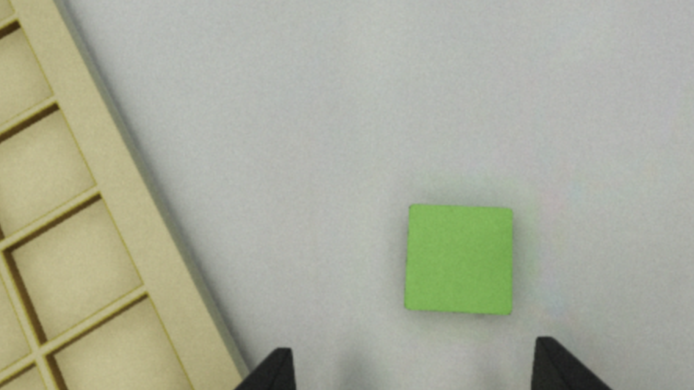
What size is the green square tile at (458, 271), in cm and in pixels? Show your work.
Real size ≈ 2.5 cm
Endpoints: (457, 312), (462, 205)
Size in the image = √((462 - 457)² + (312 - 205)²) = 107 px
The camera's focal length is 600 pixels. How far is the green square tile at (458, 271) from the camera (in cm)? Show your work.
Depth = focal length · real size / size in the image = 600 · 2.5 / 107 = 14.0 cm
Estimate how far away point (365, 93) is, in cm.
15.9
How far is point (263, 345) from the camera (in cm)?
14.4
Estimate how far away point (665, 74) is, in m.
0.155
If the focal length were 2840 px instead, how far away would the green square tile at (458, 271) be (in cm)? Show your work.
Depth = focal length · real size / size in the image = 2840 · 2.5 / 107 = 66.4 cm
